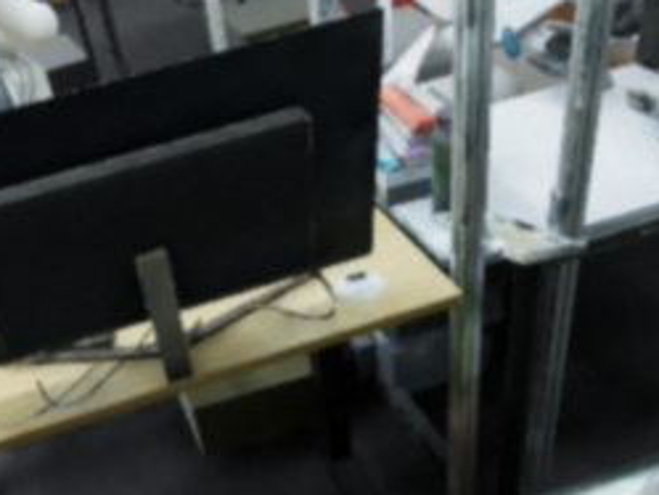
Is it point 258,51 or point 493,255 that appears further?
point 493,255

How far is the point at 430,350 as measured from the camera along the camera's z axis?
2077 millimetres

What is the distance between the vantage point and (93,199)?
3.030 feet

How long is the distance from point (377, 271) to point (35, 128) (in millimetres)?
681

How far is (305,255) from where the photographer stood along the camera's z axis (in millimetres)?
1147

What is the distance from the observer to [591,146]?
140.7cm

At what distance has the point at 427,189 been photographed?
1.649m

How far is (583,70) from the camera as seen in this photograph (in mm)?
1322

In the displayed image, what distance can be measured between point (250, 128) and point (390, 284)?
46.6 cm

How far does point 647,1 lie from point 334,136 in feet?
3.983

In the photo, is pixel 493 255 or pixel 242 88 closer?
pixel 242 88

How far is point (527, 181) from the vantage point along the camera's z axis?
5.509ft

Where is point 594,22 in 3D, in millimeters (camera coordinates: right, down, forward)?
(399, -345, 1280)

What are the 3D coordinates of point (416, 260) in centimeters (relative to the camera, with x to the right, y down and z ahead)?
(14.8, 2.7, 137.8)

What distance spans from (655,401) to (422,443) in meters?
0.612

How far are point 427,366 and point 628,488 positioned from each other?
112.4 centimetres

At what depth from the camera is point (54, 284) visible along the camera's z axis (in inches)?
38.80

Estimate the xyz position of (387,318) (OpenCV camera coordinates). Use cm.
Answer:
(9.0, 12.0, 125.0)

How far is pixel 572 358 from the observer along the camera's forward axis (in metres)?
2.230

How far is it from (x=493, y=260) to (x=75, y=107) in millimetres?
873
